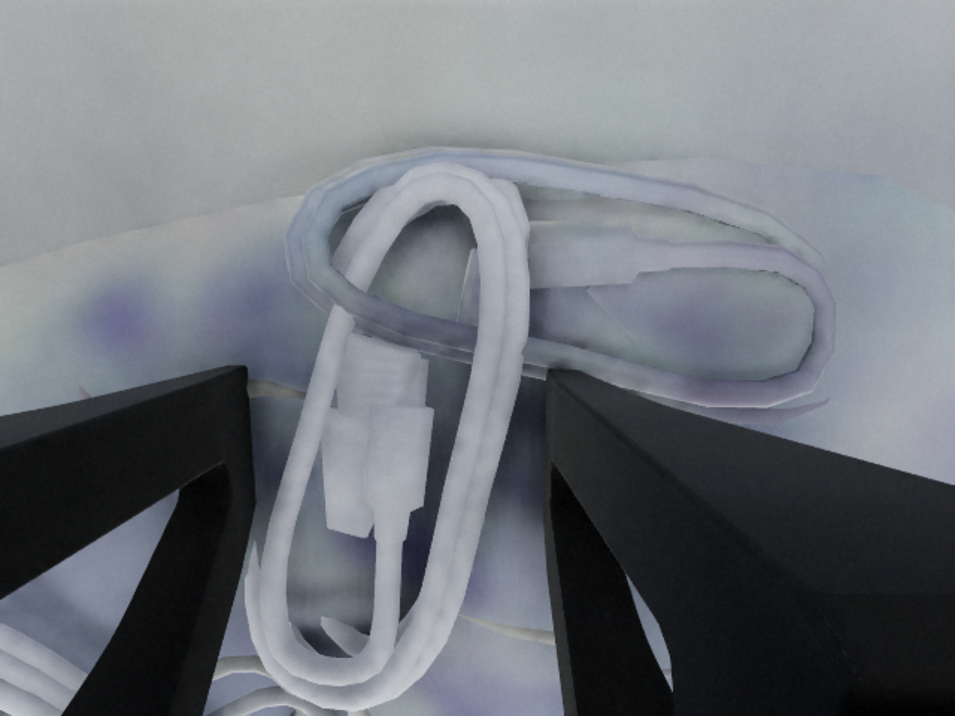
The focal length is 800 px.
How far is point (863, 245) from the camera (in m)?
0.097
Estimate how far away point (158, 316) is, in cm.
10.0
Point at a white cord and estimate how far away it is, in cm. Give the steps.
Location: (379, 431)
Endpoints: (301, 411), (498, 465)
Size in pixels = √((498 - 301)² + (465 - 411)²) = 204 px
Actual size ≈ 2.5 cm
Depth = focal length · actual size / size in pixels = 800 · 2.5 / 204 = 9.8 cm
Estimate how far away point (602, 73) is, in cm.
9.5
